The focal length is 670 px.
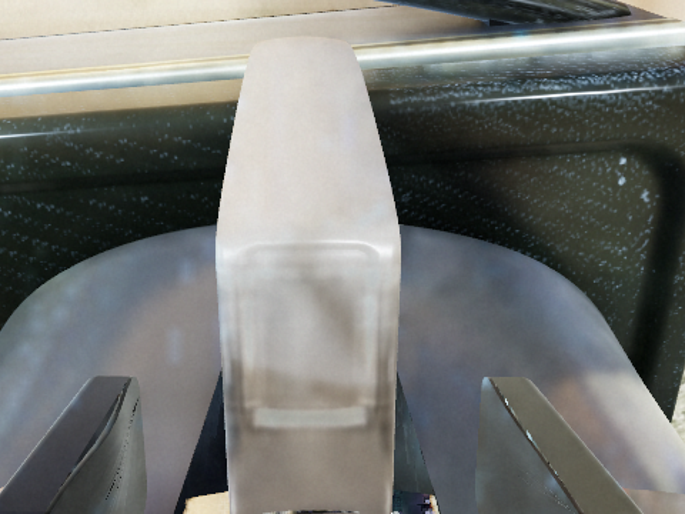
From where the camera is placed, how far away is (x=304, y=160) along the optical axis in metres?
0.119

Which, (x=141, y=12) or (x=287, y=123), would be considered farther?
(x=141, y=12)

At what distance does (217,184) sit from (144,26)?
0.168 metres

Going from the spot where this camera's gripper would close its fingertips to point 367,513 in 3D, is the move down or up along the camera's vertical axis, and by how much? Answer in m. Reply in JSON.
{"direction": "down", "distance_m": 0.021}

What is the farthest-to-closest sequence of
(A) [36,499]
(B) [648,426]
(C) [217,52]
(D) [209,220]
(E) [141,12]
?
(E) [141,12] → (C) [217,52] → (D) [209,220] → (B) [648,426] → (A) [36,499]

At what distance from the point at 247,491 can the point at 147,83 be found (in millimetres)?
206

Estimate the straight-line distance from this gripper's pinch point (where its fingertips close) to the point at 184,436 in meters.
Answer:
0.056

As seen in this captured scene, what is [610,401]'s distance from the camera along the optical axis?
182 mm

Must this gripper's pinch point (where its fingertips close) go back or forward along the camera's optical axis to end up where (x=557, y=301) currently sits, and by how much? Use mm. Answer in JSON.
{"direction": "forward", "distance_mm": 126}

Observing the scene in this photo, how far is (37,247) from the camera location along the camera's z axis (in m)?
0.264

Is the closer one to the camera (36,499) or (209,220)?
(36,499)

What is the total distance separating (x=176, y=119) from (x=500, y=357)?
13.8 cm

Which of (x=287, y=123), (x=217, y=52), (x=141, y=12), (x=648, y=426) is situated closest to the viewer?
(x=287, y=123)

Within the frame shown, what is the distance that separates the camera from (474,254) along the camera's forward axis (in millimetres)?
234

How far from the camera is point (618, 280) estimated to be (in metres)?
0.287

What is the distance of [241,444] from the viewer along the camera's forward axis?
0.387 feet

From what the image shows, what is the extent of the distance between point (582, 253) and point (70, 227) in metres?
0.206

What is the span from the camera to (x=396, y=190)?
262 millimetres

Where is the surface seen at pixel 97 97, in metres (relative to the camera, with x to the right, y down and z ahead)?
(-0.094, -0.061, 0.254)

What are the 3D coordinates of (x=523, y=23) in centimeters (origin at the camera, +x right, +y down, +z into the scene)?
(8.0, -10.4, 30.4)

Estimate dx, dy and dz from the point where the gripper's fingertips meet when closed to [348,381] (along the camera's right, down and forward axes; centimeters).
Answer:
(0.6, -0.5, 1.2)

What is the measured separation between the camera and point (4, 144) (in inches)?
9.26

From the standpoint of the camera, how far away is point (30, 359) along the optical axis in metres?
0.193

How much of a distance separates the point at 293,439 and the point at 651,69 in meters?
0.199

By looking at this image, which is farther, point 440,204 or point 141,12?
point 141,12

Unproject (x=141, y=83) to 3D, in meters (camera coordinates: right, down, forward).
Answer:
(-0.084, -0.073, 0.278)

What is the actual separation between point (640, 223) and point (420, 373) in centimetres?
15.3
